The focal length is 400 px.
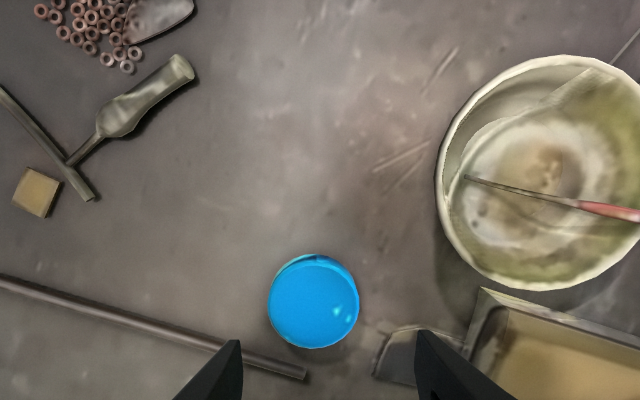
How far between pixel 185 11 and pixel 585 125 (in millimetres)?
134

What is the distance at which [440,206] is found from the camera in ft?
0.37

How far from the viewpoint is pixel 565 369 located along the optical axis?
0.420 feet

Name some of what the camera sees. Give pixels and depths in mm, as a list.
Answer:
- blue plastic cap (295,310): 136 mm
- small tan square block (35,193): 135 mm
- long rod (163,331): 142 mm
- red handled brush (601,206): 118 mm

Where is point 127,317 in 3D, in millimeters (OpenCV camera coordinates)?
(-69, 42, 141)

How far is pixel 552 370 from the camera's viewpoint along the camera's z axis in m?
0.13

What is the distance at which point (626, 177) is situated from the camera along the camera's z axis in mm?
123

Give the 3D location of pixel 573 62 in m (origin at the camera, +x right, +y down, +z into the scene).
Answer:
(0.070, -0.038, 0.109)

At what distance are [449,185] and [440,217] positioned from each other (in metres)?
0.02

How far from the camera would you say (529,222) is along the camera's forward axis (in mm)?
138

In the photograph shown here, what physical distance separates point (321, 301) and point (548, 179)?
0.291ft

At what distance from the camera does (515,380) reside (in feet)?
0.42

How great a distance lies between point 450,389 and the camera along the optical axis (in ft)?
0.27

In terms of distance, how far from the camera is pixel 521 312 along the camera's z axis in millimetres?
128

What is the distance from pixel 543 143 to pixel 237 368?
0.12m
